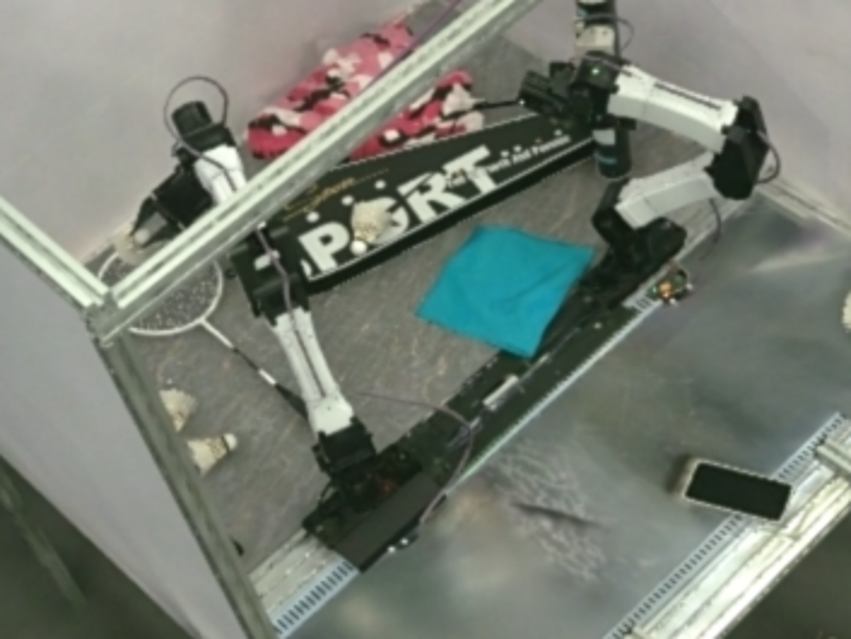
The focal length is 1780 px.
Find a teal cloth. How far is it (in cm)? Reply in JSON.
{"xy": [512, 280], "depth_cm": 295.2}
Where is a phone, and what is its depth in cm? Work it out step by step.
Position in the image: (709, 481)
Opposite edges: (689, 479), (789, 506)
Size in pixels = √((789 - 689)² + (506 - 479)²) = 104 px
Actual size ≈ 15.6 cm
Distance from the camera = focal length × actual size / size in pixels = 1780 × 15.6 / 104 = 267.0 cm
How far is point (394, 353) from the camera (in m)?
2.91
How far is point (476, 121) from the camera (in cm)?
316.1
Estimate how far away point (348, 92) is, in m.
3.20
